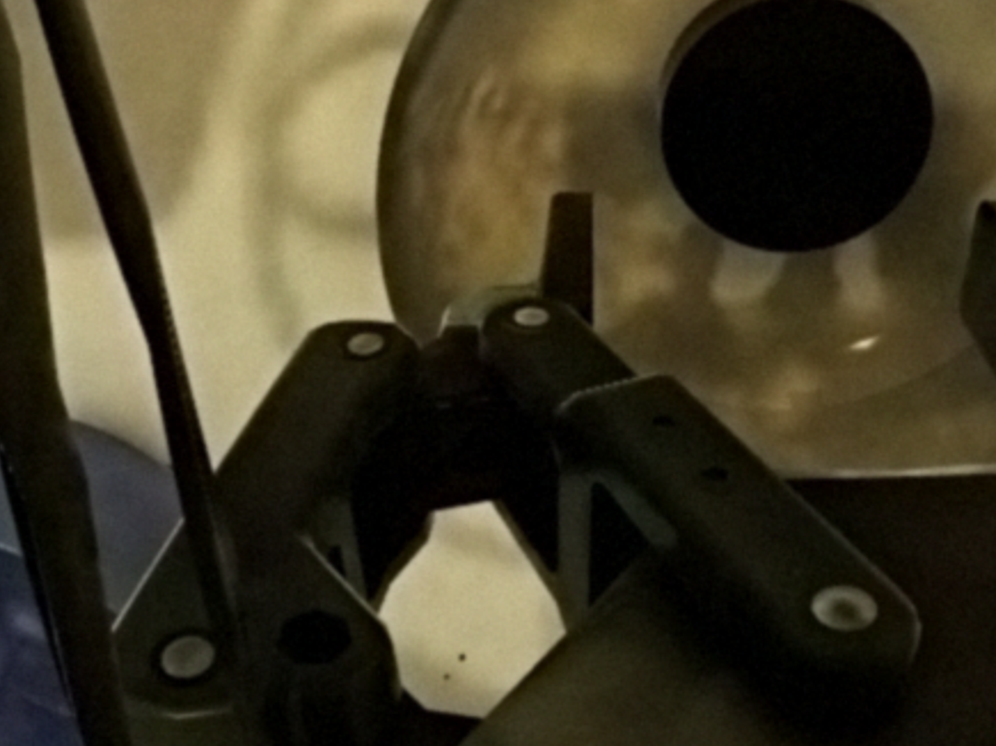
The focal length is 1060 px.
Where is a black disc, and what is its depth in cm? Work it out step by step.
Pixel: (756, 140)
Opposite edges: (657, 115), (933, 115)
Apparent size = 933 − 657 = 276 px
True size ≈ 4.9 cm
Distance = focal length × true size / apparent size = 1060 × 4.9 / 276 = 18.8 cm
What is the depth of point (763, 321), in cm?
21.2
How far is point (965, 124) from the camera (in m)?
0.192
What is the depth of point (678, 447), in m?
0.091
